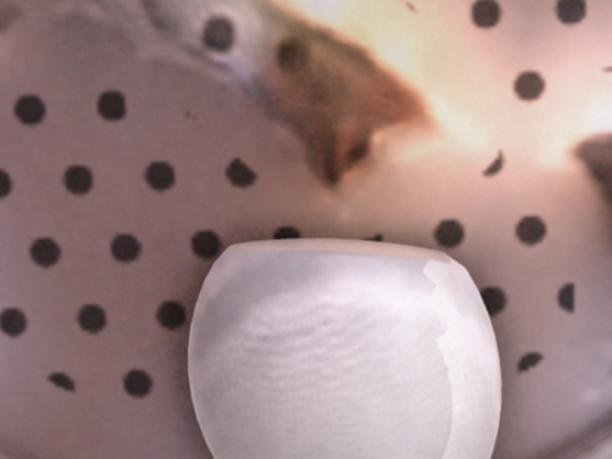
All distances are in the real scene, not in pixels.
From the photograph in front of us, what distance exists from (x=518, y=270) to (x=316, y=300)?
6.5 cm

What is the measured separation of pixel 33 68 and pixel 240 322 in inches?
3.54

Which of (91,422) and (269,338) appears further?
(91,422)

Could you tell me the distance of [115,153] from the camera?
0.730 ft

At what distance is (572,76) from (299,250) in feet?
0.285

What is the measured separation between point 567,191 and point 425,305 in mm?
58

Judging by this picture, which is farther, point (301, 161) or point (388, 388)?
point (301, 161)

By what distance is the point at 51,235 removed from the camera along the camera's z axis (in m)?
0.226

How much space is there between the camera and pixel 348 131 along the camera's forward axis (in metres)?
0.218

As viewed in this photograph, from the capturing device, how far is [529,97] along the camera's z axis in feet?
0.703

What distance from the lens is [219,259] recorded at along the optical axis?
205mm

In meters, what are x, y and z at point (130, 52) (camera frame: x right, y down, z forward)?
(-0.046, -0.046, 0.219)

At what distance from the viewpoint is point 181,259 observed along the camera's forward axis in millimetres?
225

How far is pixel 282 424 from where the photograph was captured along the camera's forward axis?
0.617 feet

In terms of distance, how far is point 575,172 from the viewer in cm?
21.6

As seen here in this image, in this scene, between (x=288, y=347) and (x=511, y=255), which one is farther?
(x=511, y=255)

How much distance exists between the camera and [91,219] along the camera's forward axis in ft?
0.739

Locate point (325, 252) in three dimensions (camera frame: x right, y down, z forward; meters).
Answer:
(0.005, 0.005, 0.192)

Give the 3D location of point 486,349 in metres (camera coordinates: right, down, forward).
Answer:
(0.044, 0.029, 0.195)

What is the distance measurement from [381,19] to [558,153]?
0.192 feet

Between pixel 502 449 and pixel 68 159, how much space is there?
14.3 centimetres
